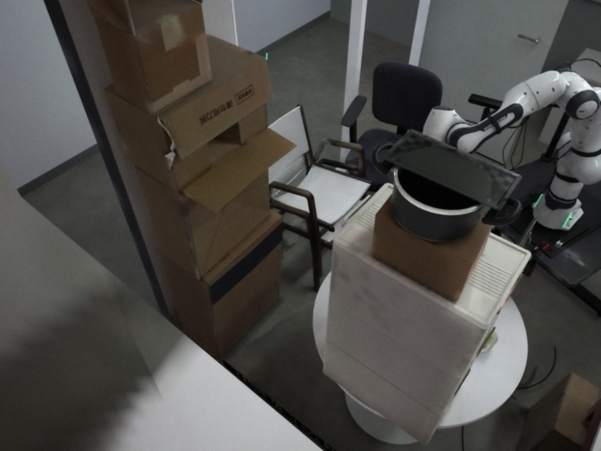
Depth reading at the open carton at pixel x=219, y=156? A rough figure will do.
7 ft
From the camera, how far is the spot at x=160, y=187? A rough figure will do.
7 ft
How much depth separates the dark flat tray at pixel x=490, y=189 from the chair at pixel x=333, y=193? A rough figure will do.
6 ft
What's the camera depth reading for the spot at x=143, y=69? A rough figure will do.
5 ft
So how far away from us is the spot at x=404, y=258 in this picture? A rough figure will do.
4 ft
